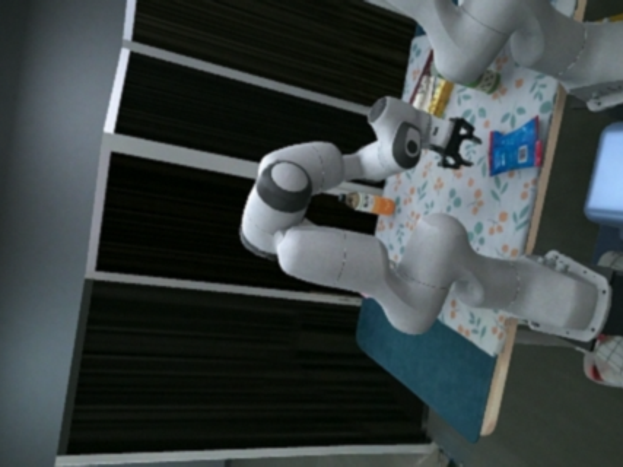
- the orange drink bottle seen at (381,205) depth: 167 cm.
- farther object (the blue snack bag seen at (505,159) | the spot at pixel (183,256)): The spot at pixel (183,256).
- the spot at pixel (263,51) depth from viewpoint: 206 cm.
- range to the spot at pixel (374,440): 234 cm.
- the spot at pixel (247,41) depth estimate: 201 cm.
- the spot at pixel (133,202) camera range: 176 cm.
- distance camera to the spot at pixel (507,110): 126 cm.
- the spot at pixel (237,191) range from camera: 185 cm.
